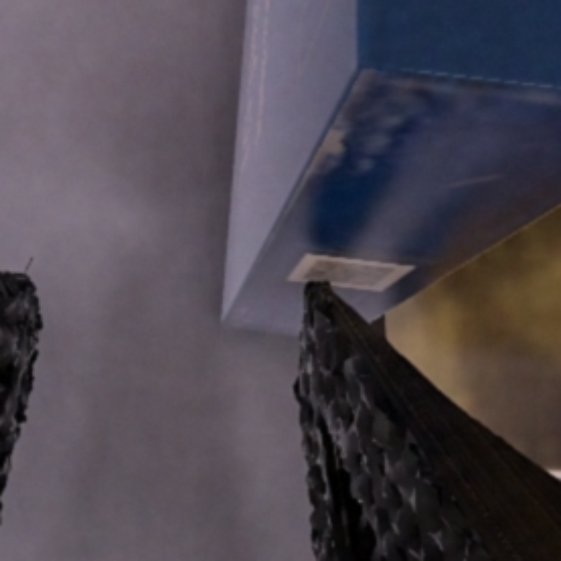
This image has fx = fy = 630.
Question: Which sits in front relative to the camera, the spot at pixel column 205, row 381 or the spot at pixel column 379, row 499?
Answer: the spot at pixel column 379, row 499

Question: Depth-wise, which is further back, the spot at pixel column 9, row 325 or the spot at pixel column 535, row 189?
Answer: the spot at pixel column 9, row 325

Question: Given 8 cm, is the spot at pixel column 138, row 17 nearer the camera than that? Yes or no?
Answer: no

